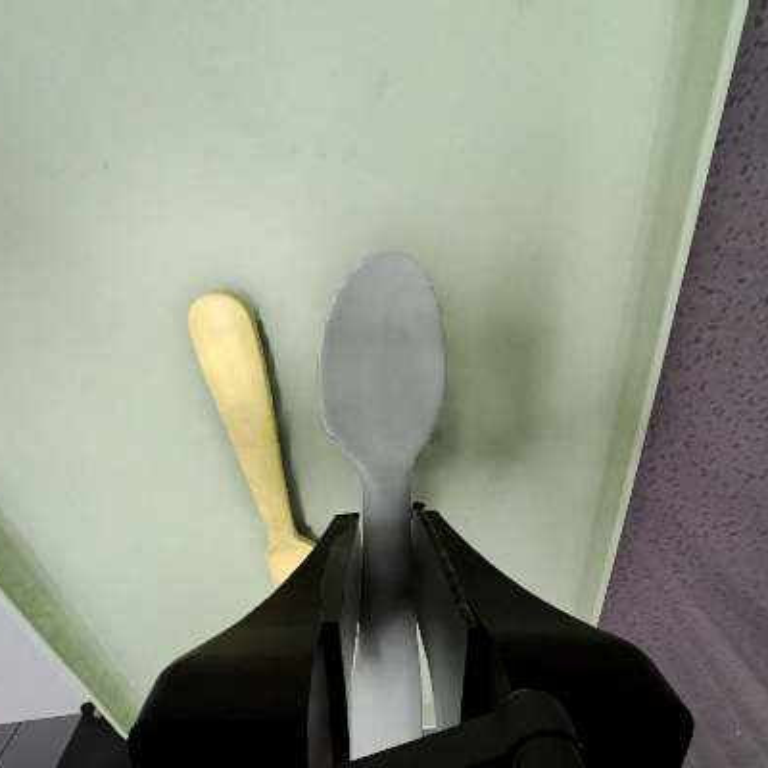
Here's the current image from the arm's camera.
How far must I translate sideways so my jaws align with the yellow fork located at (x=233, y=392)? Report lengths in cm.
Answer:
left by 5.0
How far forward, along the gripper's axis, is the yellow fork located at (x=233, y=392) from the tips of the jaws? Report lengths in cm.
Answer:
2.3
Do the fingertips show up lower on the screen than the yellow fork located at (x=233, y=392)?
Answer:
yes
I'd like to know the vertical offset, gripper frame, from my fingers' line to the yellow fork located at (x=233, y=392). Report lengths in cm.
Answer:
up by 4.4
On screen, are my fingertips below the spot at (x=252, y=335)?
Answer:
yes
